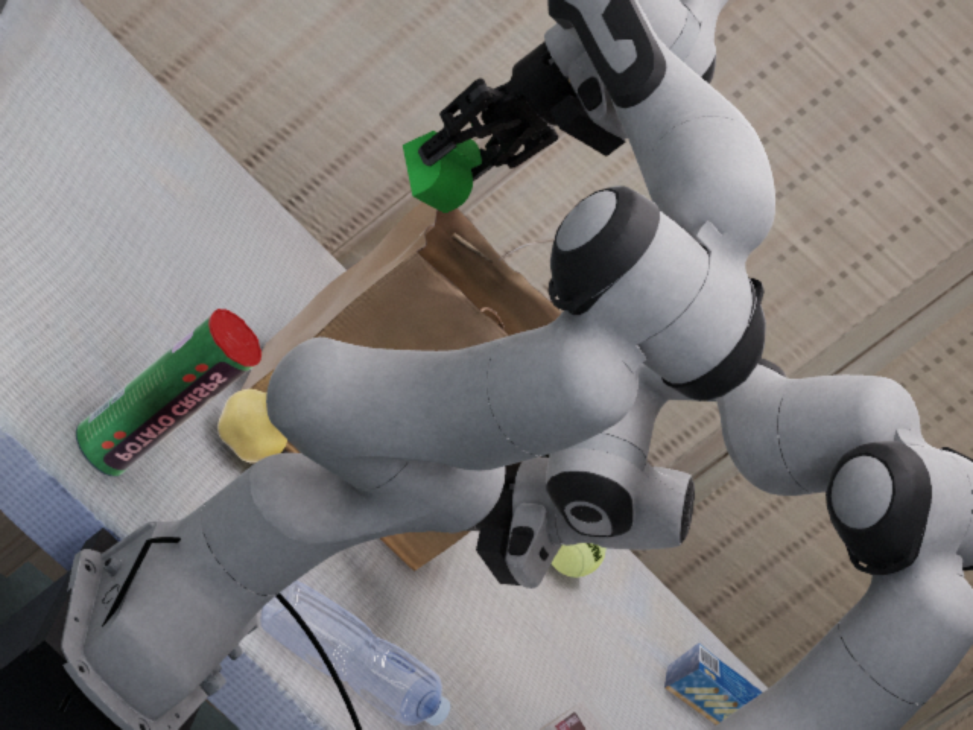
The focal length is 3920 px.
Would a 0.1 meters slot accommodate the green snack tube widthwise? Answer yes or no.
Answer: Yes
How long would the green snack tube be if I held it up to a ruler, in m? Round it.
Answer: 0.2
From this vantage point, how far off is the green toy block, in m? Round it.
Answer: 3.9
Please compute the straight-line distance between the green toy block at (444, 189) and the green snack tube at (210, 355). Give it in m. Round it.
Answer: 0.3
